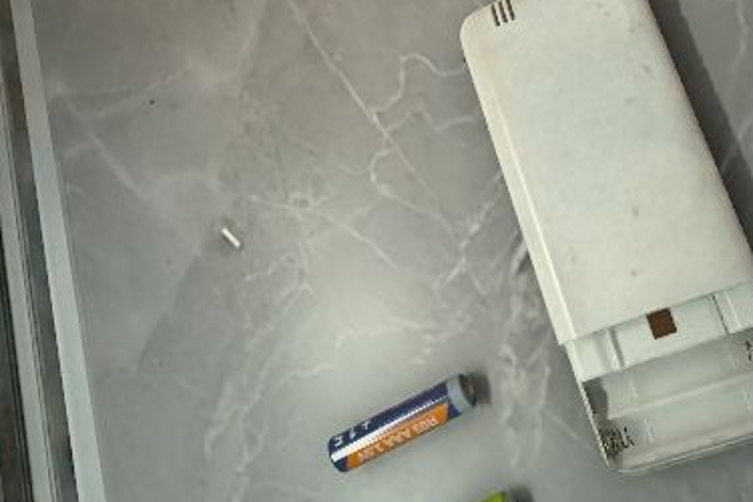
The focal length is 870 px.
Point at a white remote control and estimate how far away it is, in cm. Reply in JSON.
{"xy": [643, 294], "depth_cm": 21.2}
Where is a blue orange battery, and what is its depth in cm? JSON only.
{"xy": [376, 432], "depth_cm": 23.4}
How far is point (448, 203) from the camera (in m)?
0.254
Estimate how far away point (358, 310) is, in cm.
25.5
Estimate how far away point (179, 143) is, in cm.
29.1
